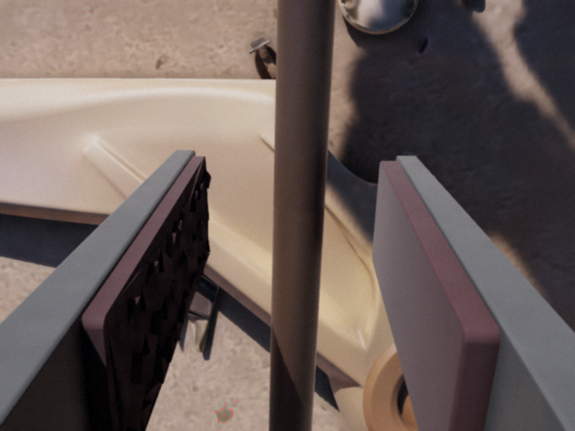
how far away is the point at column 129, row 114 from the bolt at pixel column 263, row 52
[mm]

86

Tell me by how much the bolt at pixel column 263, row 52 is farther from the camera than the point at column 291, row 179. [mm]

240

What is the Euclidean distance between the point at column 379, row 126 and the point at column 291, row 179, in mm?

256

